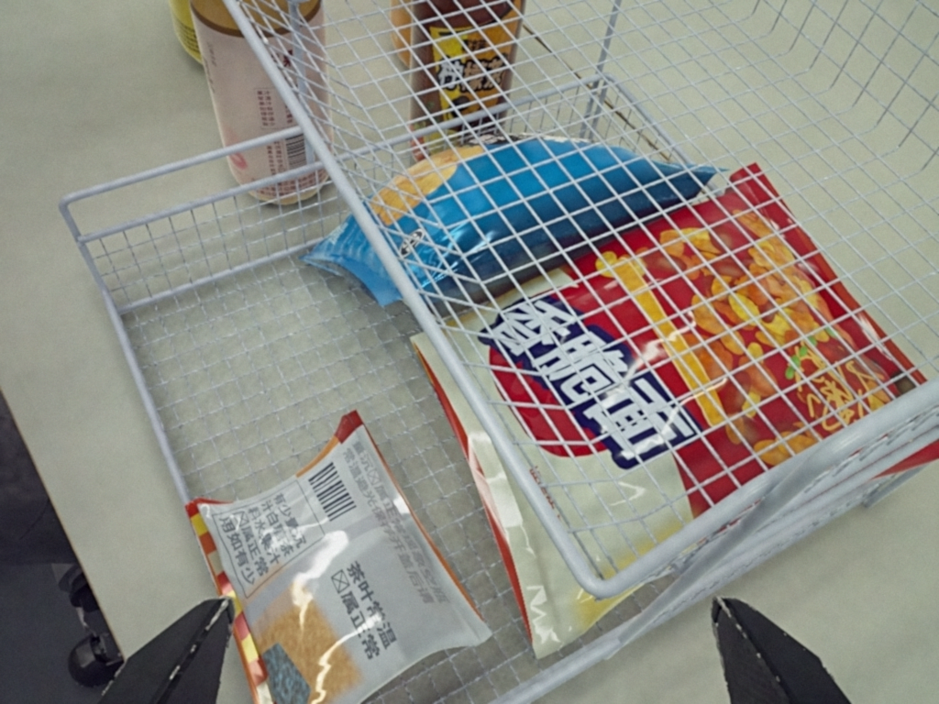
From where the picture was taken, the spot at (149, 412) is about thirty-six centimetres away.
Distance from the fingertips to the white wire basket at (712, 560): eight centimetres.
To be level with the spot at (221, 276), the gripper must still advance twenty-nine centimetres.
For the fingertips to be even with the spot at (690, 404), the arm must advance fifteen centimetres.
